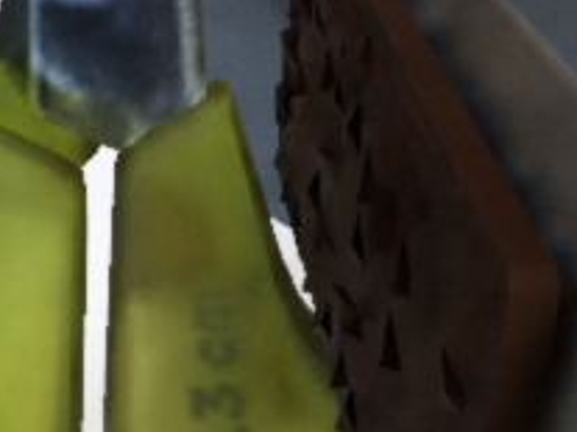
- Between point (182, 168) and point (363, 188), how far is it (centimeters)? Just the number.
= 2.5
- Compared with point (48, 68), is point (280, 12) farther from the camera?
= yep
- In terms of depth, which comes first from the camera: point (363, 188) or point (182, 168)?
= point (363, 188)
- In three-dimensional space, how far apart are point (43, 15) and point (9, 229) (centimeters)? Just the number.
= 1.8
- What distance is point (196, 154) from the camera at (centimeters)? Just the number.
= 8.4
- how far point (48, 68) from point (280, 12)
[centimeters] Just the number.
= 109.4
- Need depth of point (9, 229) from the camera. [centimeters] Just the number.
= 8.4
